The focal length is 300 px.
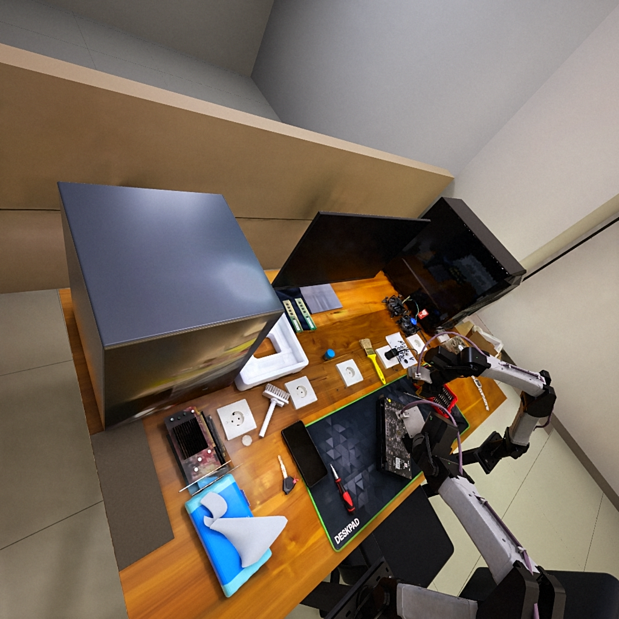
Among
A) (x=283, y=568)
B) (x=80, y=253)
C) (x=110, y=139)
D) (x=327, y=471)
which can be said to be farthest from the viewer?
(x=110, y=139)

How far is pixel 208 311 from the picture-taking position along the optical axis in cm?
50.9

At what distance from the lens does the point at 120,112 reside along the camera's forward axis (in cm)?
100.1

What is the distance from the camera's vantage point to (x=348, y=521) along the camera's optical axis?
0.805 m

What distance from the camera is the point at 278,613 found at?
0.637 metres

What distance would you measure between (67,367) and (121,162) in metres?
0.901

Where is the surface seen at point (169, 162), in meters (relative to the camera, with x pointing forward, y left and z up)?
(1.221, 0.561, 0.590)

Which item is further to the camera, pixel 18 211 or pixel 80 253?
pixel 18 211

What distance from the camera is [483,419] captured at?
51.71 inches

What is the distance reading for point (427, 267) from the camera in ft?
4.569

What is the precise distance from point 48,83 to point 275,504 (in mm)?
1301

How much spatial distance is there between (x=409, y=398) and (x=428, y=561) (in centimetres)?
59.1

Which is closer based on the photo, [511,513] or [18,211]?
[18,211]

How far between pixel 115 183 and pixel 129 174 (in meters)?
0.066

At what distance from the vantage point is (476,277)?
4.081 ft

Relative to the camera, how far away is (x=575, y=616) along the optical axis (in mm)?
756

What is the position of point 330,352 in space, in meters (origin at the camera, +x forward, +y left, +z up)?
(1.060, -0.075, -0.148)
